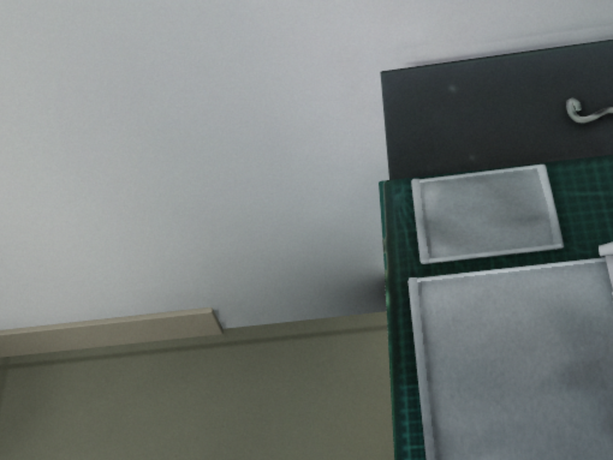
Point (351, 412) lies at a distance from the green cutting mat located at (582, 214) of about 0.8 meters.
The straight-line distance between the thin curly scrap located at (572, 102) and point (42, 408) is 1.2 meters.
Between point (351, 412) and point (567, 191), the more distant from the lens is point (351, 412).
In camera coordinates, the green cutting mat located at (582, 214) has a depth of 0.8 meters.
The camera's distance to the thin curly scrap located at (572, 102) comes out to 0.8 meters.
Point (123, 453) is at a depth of 1.5 meters.
